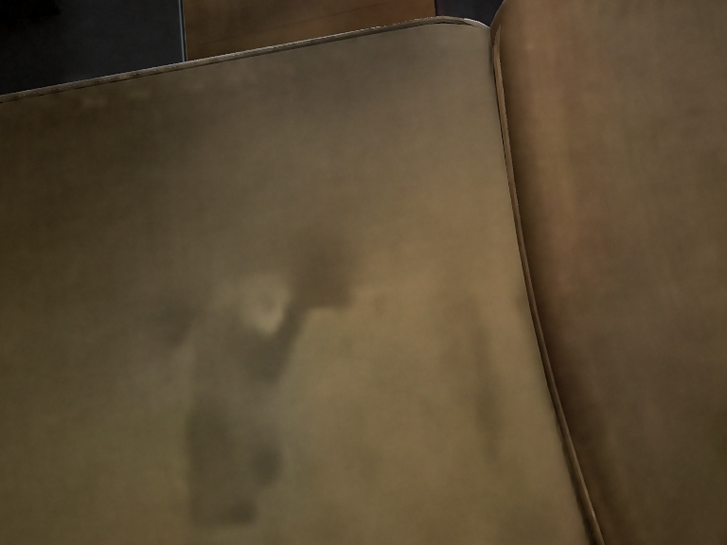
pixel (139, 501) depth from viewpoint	772 mm.
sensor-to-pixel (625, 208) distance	797 mm.
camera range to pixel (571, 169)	806 mm.
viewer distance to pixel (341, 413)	783 mm.
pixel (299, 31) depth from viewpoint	1304 mm.
